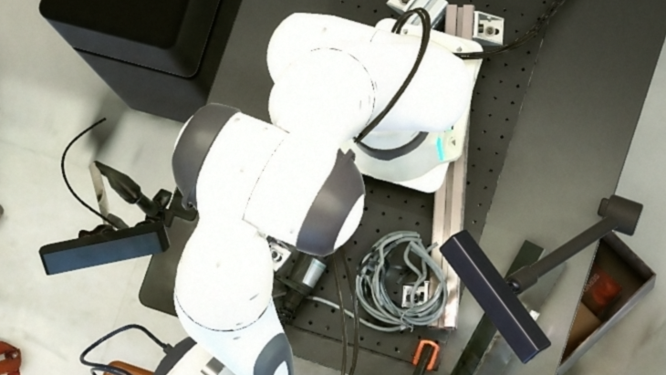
**If you stretched a string from the long flat black bar at 468,374 straight to point 181,356, how long would it be? Use meters. Number only.**
0.48

**Estimate, in the real 3D scene, the distance from point 258,10 to point 595,177. Use meters. Number only.**
0.55

**please estimate depth for point 453,88
Use meters. Number only.**
2.37

**Estimate how far from the lens the long flat black bar at 468,374 is. Use meters. Number only.**
2.72

**Answer this for the image: point 181,356 closer to the camera than point 450,3?**
yes

**Determine whether point 389,266 is located at a distance greater than 4 m from the camera.**
no

